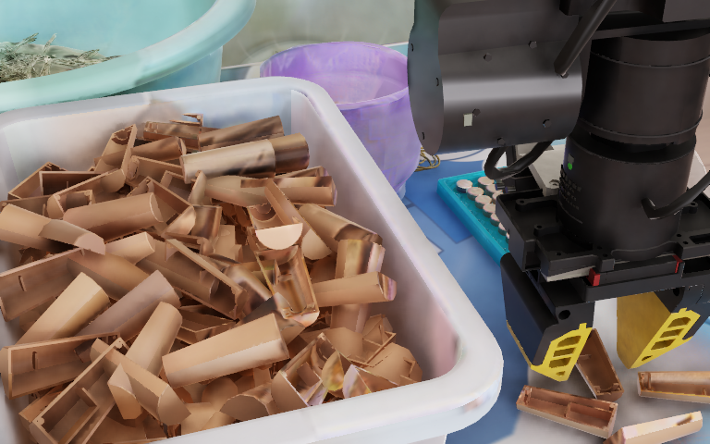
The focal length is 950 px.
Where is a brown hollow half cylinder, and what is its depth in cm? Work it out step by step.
Pixel: (299, 281)
Endpoints: (270, 291), (310, 280)
Apparent size = sqrt((310 - 270)^2 + (291 - 280)^2) = 41 px
Real size: about 1.8 cm
Depth = focal length * real size / apparent size = 950 * 1.8 / 41 = 41.7 cm
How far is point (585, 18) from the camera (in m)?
0.352
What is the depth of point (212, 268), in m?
0.409
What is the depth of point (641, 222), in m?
0.425
